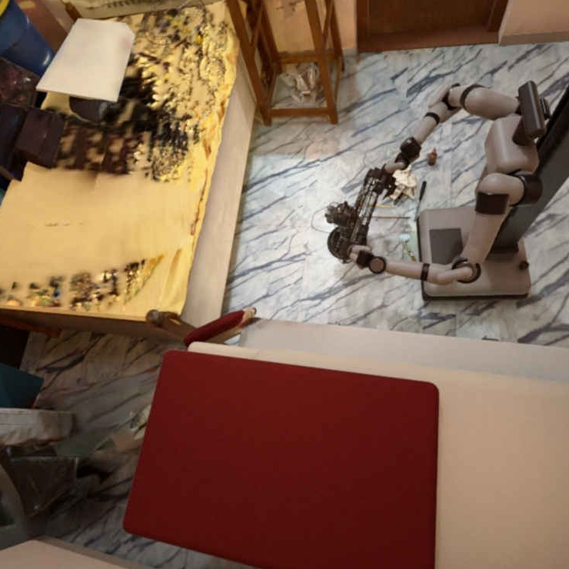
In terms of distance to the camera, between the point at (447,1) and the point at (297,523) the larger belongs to the point at (447,1).
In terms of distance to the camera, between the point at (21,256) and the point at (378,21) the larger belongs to the point at (378,21).
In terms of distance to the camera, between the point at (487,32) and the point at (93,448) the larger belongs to the point at (487,32).
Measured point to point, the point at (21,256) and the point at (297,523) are 1.75m apart.
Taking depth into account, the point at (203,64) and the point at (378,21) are 1.37m apart.
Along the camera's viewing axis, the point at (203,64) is 2.07m out.
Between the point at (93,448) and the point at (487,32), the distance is 3.37m.
